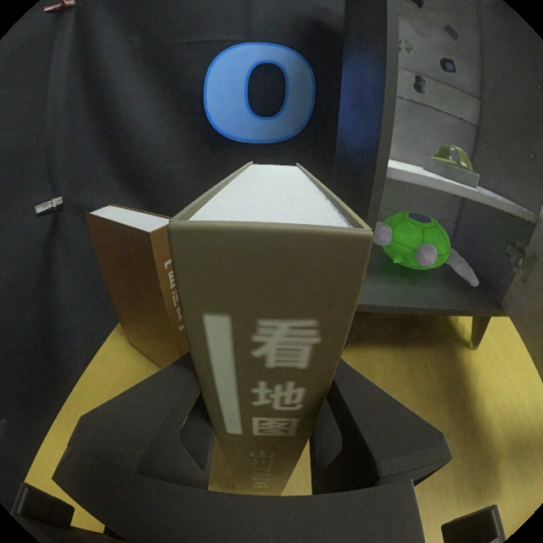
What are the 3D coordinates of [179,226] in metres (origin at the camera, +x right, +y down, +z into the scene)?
(-0.017, -0.008, 0.042)

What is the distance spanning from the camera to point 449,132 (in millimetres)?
435

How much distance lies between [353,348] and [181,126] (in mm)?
719

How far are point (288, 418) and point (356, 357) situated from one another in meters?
0.402

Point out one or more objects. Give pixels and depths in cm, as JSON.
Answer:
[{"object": "dark olive-brown book", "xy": [269, 293], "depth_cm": 4.8}]

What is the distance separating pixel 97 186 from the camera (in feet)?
2.073

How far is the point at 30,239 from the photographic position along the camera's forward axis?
0.482 meters

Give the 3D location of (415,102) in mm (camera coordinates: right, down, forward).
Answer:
(341, -401, 415)

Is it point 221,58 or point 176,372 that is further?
point 221,58

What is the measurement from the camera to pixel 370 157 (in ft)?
0.876

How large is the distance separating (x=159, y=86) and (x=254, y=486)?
2.757 feet

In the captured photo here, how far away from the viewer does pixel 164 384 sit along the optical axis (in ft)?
0.181

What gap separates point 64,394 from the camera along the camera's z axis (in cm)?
64.3

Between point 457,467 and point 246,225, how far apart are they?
0.458m

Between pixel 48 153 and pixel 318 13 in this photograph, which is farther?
pixel 48 153

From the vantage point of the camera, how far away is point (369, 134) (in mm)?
266

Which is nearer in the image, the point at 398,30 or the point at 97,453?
the point at 97,453

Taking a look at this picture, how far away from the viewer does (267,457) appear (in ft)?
0.315
